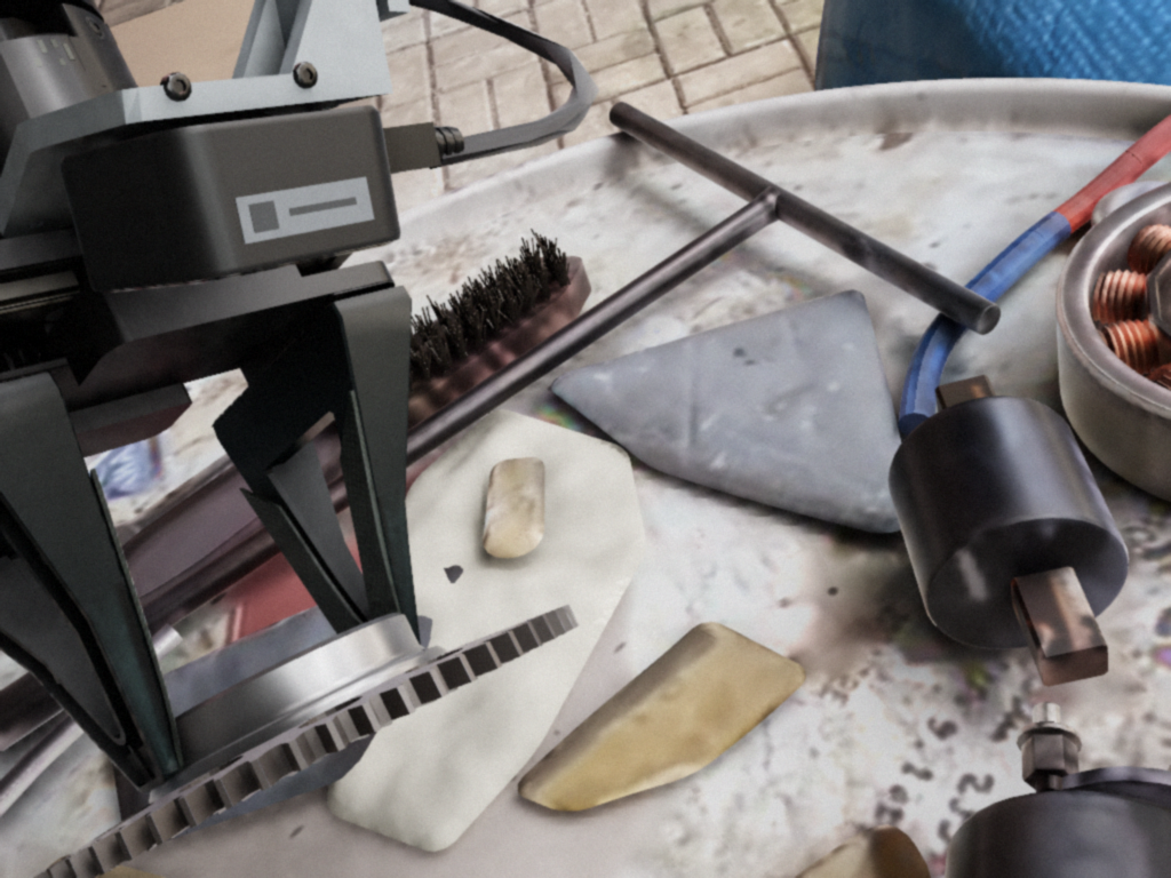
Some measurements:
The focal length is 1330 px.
Operator: Guess the length of the yellow-tan flat fragment located at 748,686. (in cm) Number only.
Robot: 6.3
Operator: Could you check which is nearer to the camera, the yellow-tan flat fragment located at 748,686 or the toothed metal gear?
Robot: toothed metal gear
Operator: How far does the small beige block located at 503,539 lie from the point of view of this shot? (in cm) Number only.
Robot: 38.0
